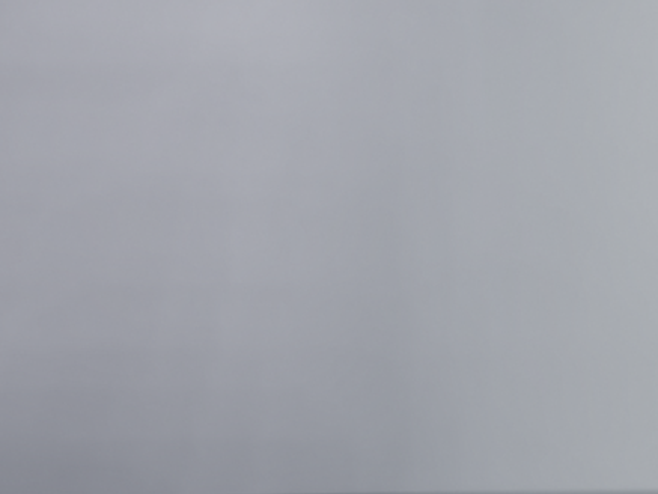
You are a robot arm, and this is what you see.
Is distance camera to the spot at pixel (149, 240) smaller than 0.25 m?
yes

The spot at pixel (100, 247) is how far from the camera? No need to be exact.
roughly 0.11 m

